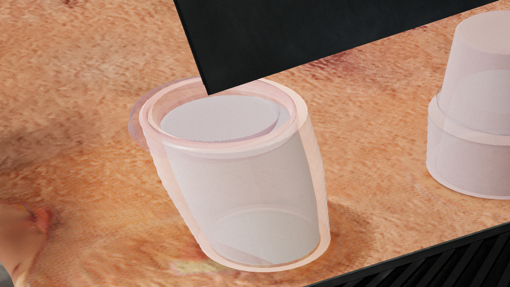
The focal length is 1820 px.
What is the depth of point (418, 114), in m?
0.600
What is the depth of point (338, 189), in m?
0.555
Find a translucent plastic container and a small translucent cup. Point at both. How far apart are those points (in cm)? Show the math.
Translucent plastic container: pixel (229, 113), depth ~ 51.0 cm
Small translucent cup: pixel (474, 128), depth ~ 54.0 cm
Difference across the image ~ 7.2 cm
Depth difference = 54.0 - 51.0 = 3.0 cm
Distance = sqrt(difference across the image**2 + depth difference**2) = sqrt(7.2**2 + 3.0**2) = 7.8 cm
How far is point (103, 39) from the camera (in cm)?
66.1
